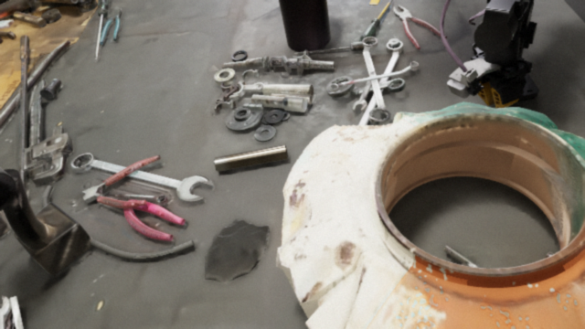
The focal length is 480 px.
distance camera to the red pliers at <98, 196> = 98.1 cm
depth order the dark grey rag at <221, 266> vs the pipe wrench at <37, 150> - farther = The pipe wrench
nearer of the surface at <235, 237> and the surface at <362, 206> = The surface at <362, 206>
